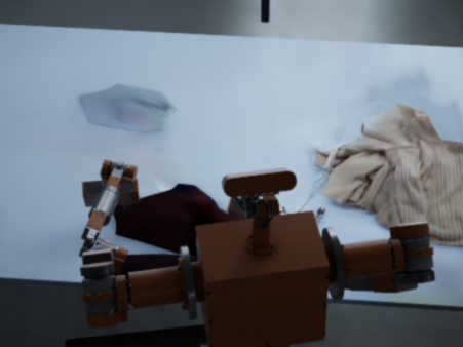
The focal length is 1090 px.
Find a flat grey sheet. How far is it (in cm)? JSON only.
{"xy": [138, 115], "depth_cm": 362.3}
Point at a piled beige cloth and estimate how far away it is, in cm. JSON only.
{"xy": [392, 135], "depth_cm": 338.8}
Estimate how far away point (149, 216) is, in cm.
328.9
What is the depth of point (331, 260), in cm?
244.2
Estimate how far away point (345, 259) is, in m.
2.45
